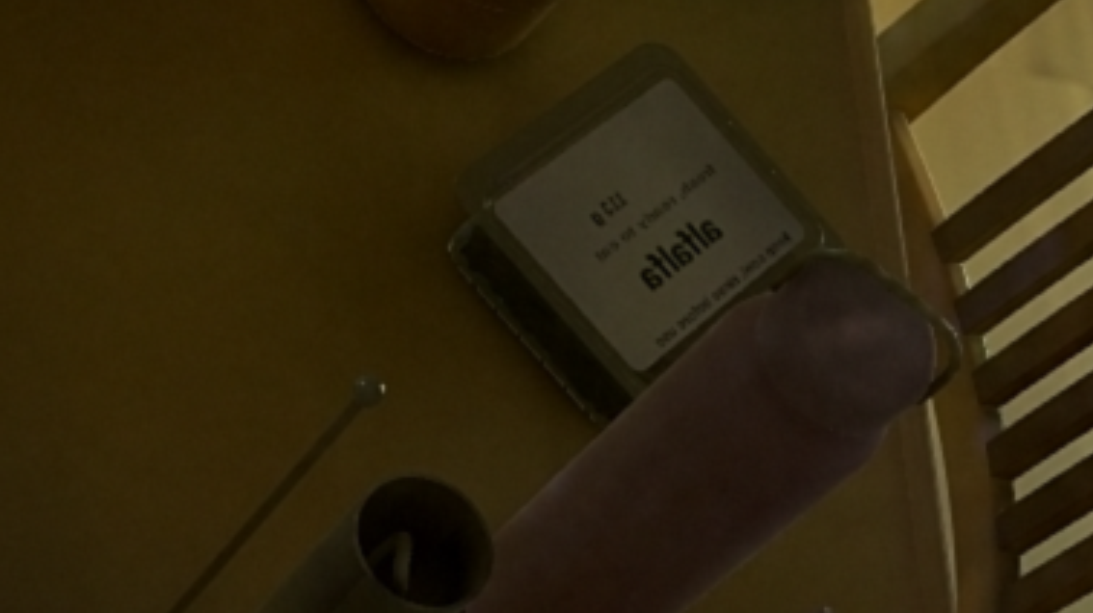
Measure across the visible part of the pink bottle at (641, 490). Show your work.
Physical span ≈ 6.9 cm
Opposite edges: (596, 436), (719, 582)
Span in pixels = √((719 − 596)² + (582 − 436)²) = 191 px
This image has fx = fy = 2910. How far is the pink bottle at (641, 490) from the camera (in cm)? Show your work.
Depth = focal length × physical span / span in pixels = 2910 × 6.9 / 191 = 105.1 cm
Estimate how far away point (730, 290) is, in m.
1.188
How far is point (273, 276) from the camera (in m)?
1.153
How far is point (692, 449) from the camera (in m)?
0.987
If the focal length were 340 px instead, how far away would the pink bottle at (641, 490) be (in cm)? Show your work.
Depth = focal length × physical span / span in pixels = 340 × 6.9 / 191 = 12.3 cm
